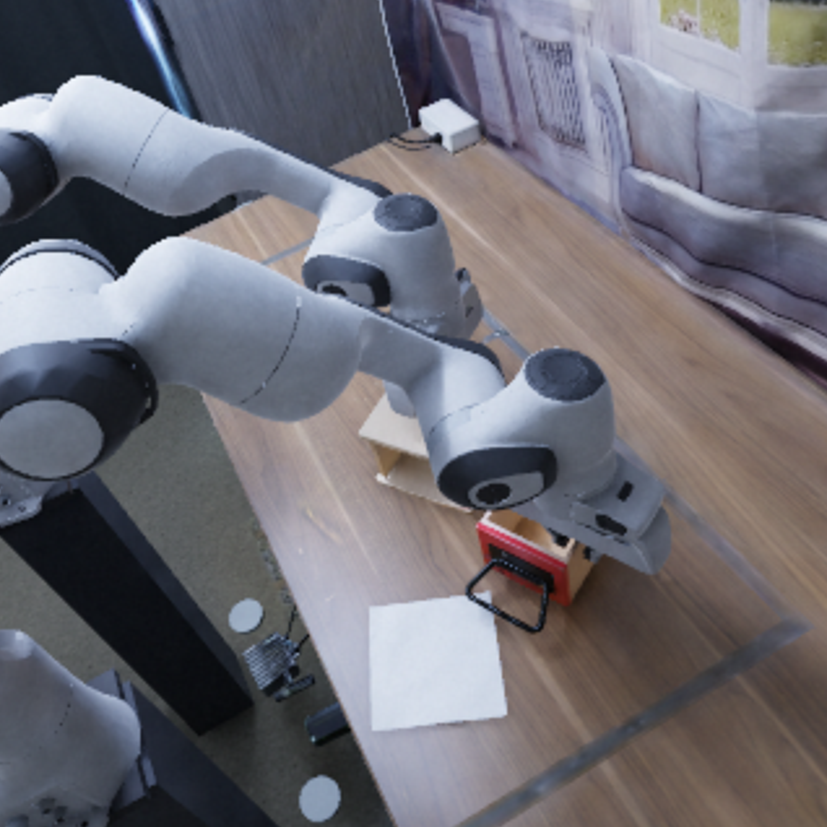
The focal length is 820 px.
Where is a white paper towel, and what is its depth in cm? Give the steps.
Position in the image: (414, 685)
Edges: (372, 669), (499, 654)
Size in pixels = sqrt((499 - 372)**2 + (669 - 654)**2) = 128 px
Real size ~ 15.0 cm
Depth = focal length * real size / size in pixels = 820 * 15.0 / 128 = 96.1 cm
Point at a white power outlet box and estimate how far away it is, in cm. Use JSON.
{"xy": [461, 128], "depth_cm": 167.0}
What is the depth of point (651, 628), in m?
0.934
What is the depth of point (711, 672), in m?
0.887
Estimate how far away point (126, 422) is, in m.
0.557
